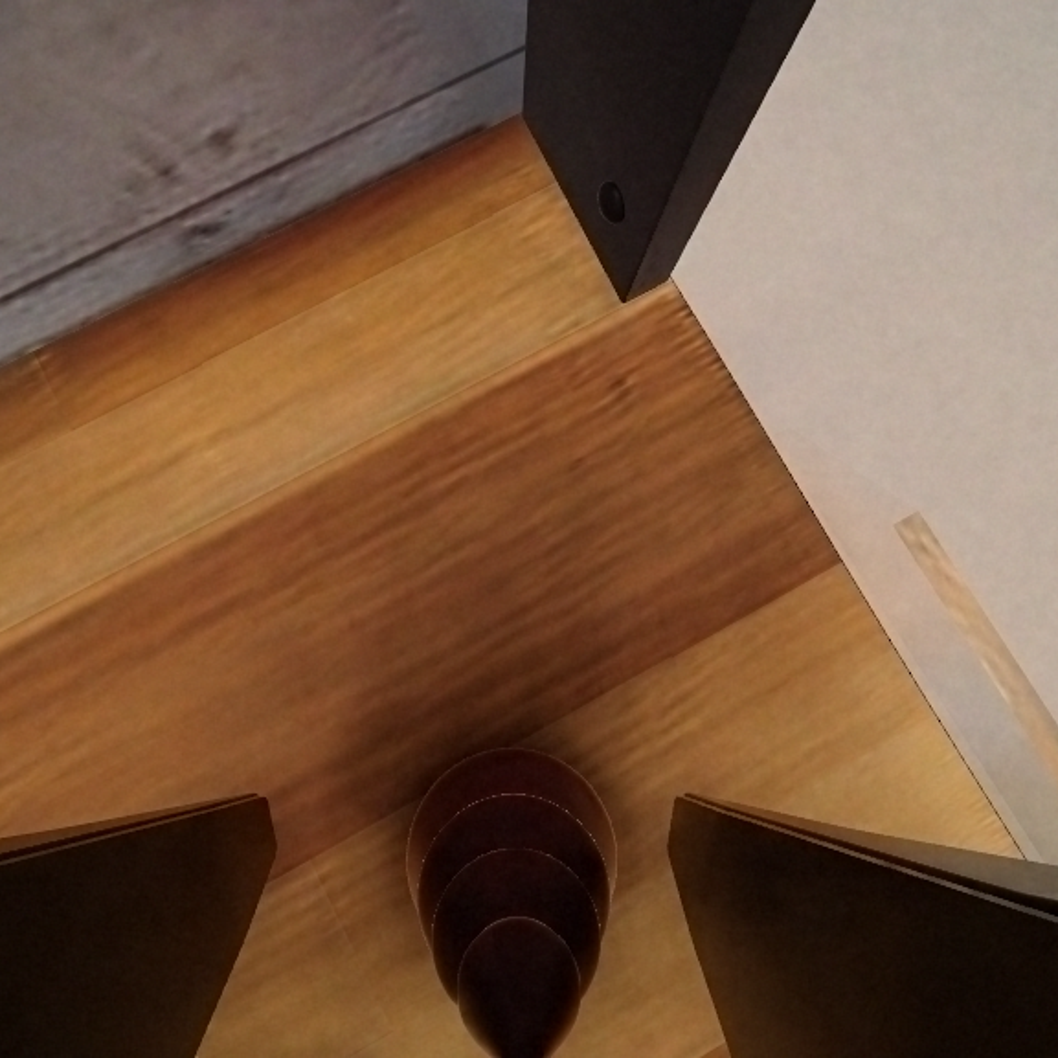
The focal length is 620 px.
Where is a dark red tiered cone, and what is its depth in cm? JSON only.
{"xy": [511, 943], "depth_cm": 6.6}
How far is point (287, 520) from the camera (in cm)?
11.5
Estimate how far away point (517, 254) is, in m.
0.12
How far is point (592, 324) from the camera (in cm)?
12.0
